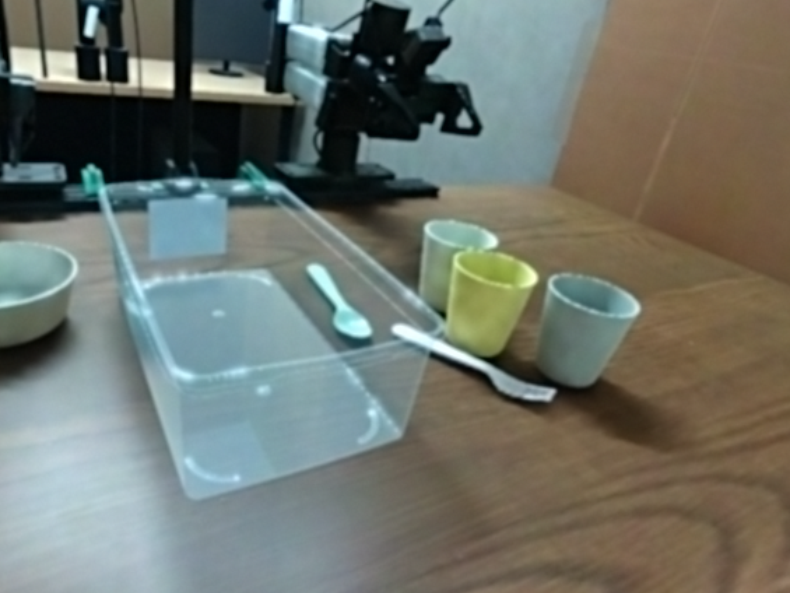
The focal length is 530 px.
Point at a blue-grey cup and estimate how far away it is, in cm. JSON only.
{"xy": [578, 326], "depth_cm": 45.1}
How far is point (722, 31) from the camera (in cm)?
86.2
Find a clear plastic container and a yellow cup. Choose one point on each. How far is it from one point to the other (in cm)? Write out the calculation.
Clear plastic container: pixel (311, 327), depth ≈ 51.2 cm
Yellow cup: pixel (483, 312), depth ≈ 47.8 cm
Gap across the image ≈ 15.8 cm
Depth gap = 51.2 − 47.8 = 3.4 cm
Total distance = √(gap across the image² + depth gap²) = √(15.8² + 3.4²) = 16.2 cm
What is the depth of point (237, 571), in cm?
28.7
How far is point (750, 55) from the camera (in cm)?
83.2
